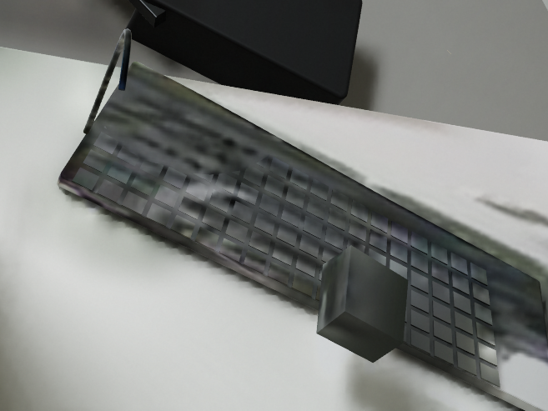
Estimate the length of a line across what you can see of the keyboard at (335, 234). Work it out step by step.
Physical size ≈ 12.7 cm
Endpoints: (303, 303), (360, 183)
Size in the image = √((360 − 303)² + (303 − 183)²) = 133 px
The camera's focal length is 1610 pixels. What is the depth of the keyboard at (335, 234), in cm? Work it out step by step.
Distance = focal length × physical size ÷ size in the image = 1610 × 12.7 ÷ 133 = 153.7 cm
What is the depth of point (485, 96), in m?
2.459
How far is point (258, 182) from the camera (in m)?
1.463
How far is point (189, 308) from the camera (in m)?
1.435
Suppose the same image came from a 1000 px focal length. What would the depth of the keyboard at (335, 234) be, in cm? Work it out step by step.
Distance = focal length × physical size ÷ size in the image = 1000 × 12.7 ÷ 133 = 95.5 cm
